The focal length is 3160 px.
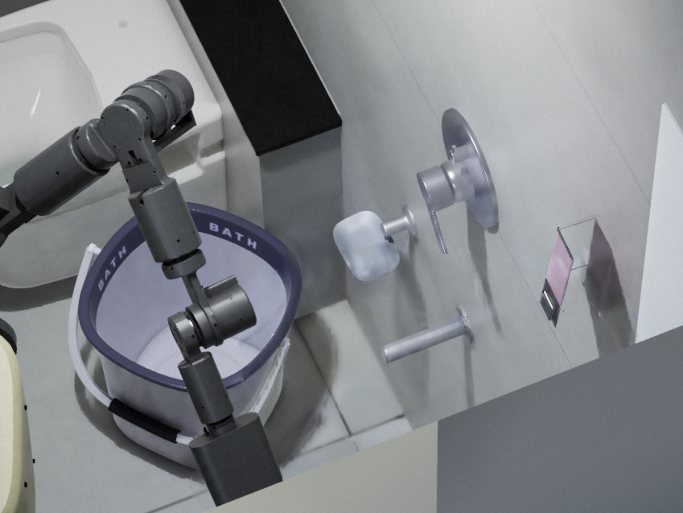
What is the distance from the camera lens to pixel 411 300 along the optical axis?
4.950 metres

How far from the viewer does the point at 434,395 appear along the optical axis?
5.033 meters

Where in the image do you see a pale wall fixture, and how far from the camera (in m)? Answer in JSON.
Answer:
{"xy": [366, 254], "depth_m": 4.763}

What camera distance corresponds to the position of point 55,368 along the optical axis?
17.631 feet

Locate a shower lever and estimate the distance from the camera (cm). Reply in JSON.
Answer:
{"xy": [433, 186], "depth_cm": 427.2}

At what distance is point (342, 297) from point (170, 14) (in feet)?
1.906

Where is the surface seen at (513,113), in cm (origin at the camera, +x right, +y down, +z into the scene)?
(21.8, -18.1, 399.5)

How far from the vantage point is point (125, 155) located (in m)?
4.010

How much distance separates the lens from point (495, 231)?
4.298 metres

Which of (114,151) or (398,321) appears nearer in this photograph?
(114,151)

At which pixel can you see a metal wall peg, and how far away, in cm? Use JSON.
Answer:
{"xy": [401, 346], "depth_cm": 462.7}

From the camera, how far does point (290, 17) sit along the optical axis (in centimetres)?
505.7

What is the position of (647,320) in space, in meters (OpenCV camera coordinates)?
(0.362, 0.075, 3.744)

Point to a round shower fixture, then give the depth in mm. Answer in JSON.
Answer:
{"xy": [457, 132], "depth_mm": 4263}

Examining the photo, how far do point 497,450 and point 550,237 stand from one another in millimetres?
1609

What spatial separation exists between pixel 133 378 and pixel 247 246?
292 mm

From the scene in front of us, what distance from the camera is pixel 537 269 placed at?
415.6 cm

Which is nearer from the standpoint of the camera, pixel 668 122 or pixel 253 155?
pixel 668 122

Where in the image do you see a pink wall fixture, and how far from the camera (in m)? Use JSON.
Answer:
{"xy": [565, 266], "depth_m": 3.816}

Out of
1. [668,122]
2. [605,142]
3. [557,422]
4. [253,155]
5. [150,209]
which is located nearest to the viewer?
[557,422]

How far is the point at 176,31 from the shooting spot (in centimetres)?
521.7

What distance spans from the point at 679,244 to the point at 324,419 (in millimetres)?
1859
